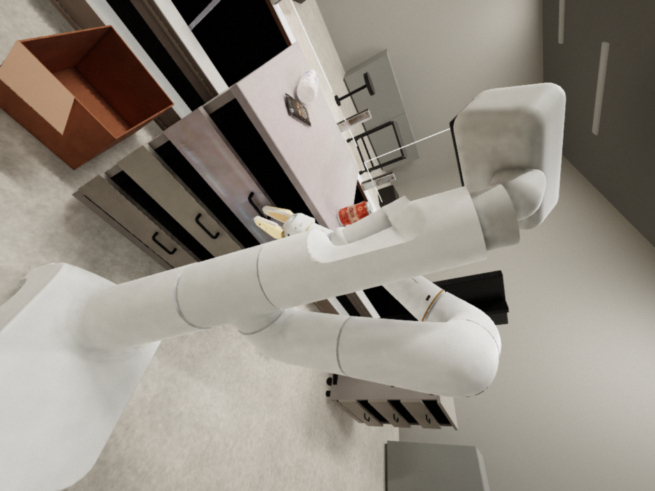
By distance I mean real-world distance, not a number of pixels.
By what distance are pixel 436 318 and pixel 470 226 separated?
258 millimetres

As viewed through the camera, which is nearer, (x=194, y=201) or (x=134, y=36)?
(x=194, y=201)

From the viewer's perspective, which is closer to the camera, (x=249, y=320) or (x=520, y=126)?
(x=520, y=126)

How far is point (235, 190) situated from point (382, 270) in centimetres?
56.7

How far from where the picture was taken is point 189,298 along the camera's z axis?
1.829 ft

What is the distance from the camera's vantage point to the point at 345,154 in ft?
3.977

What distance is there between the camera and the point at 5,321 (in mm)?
625

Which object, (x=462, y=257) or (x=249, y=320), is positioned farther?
(x=249, y=320)

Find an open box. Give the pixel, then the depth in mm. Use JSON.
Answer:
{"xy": [72, 110], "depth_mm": 869}

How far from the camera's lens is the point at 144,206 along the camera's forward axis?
1.087 meters

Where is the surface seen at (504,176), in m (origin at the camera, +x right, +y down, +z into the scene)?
(0.262, -0.102, 0.406)

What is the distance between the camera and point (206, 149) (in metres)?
0.734

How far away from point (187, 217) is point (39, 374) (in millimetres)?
531

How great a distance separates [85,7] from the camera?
1050 mm

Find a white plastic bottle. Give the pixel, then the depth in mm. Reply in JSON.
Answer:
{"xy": [308, 94], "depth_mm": 871}

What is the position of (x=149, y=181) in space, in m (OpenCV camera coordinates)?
(-0.553, -0.200, 0.850)

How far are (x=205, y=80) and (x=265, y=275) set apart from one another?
1106 mm

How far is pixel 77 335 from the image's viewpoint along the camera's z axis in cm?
69.3

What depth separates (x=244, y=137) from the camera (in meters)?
0.989
